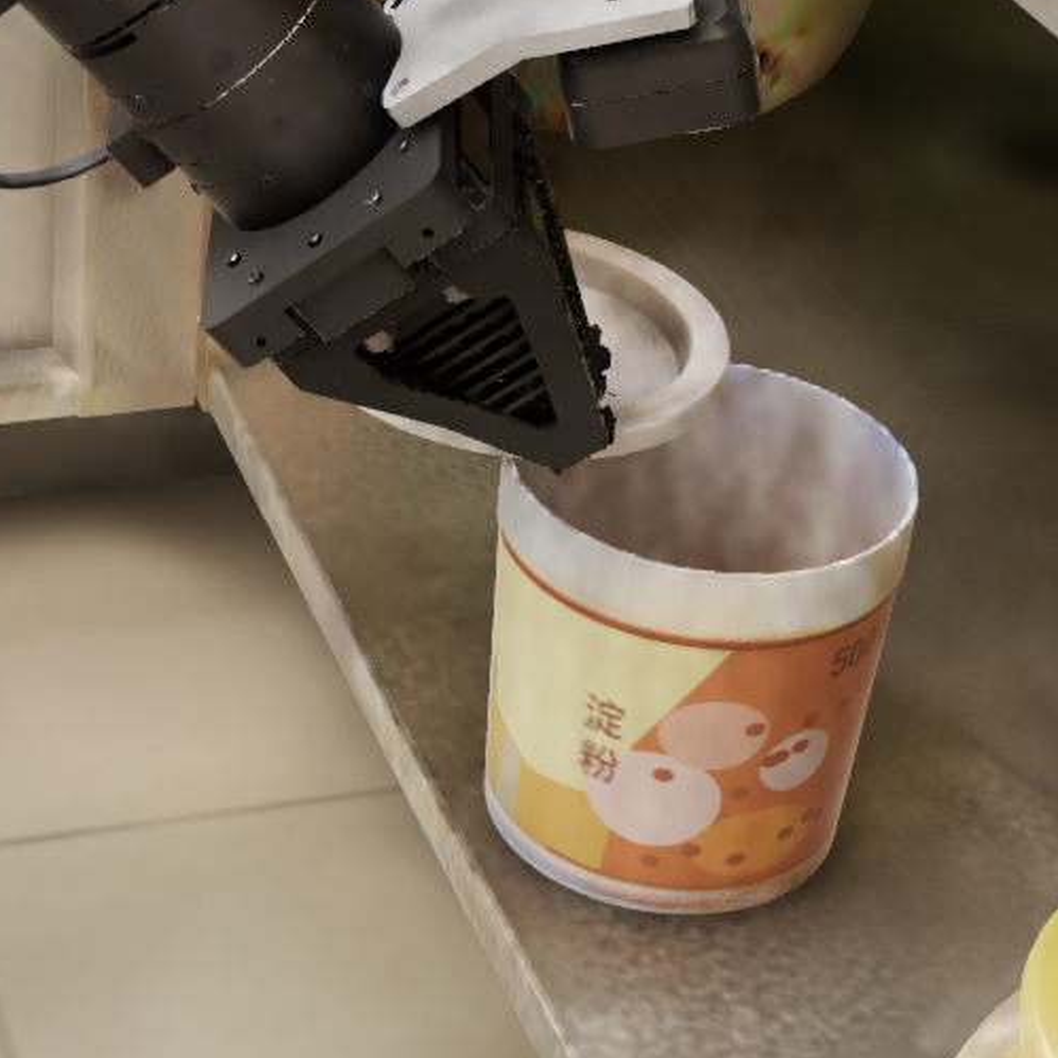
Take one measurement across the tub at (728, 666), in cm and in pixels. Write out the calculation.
True size ~ 15.6 cm
Opposite edges: (625, 907), (734, 362)
Apparent size = sqrt((734 - 625)**2 + (907 - 362)**2) = 556 px
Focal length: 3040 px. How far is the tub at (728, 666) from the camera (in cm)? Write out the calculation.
Depth = focal length * true size / apparent size = 3040 * 15.6 / 556 = 85.3 cm
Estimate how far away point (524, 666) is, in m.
0.810
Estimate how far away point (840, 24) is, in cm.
123.6
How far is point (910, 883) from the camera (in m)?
0.850
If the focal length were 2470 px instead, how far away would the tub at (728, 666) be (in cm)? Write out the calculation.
Depth = focal length * true size / apparent size = 2470 * 15.6 / 556 = 69.3 cm
